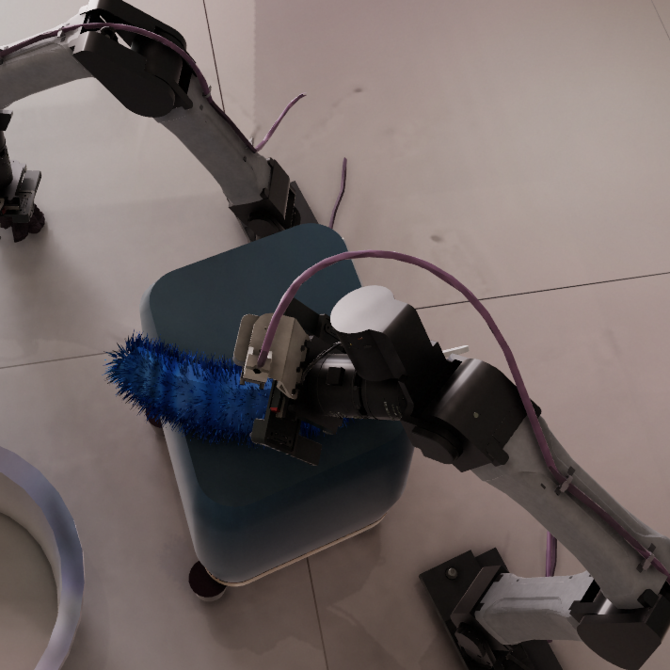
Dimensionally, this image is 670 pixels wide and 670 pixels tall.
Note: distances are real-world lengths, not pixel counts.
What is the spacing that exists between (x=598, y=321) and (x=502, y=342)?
0.71 meters

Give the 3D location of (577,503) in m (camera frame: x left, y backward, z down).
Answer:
(-0.198, -0.847, 0.138)

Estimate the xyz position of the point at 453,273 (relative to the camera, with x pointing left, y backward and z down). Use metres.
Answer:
(-0.176, -1.538, -0.092)

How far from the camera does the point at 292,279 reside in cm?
116.2

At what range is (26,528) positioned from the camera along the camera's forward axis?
1304mm

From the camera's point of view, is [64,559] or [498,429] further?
[64,559]

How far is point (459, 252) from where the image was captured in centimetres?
155.6

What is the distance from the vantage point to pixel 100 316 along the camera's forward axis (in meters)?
1.46

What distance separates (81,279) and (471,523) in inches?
25.25

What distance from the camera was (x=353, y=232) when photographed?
156.0 cm

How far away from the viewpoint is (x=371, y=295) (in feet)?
2.84

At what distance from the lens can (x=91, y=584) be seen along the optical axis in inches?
50.83

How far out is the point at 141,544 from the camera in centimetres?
131.8

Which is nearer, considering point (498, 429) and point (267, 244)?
point (498, 429)

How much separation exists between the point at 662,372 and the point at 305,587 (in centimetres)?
59.8

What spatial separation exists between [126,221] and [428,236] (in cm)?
44.9

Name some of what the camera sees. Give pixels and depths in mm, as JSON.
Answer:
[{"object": "blue feather duster", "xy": [187, 390], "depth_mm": 1026}]

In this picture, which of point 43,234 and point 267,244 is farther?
point 43,234
